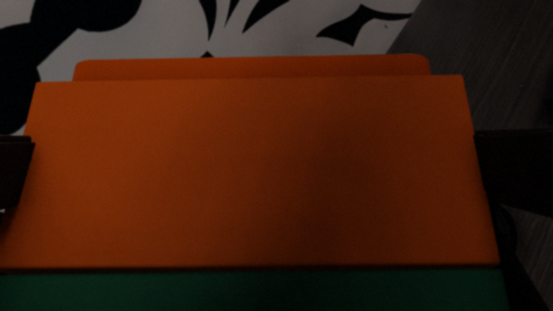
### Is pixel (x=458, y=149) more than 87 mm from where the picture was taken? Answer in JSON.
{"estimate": false}

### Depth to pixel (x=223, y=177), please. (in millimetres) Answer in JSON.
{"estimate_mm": 63}

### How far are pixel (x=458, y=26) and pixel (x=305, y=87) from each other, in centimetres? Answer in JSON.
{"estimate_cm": 53.5}

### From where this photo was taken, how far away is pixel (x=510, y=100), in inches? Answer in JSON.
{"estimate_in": 15.3}

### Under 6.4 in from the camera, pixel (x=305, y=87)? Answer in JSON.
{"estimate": true}

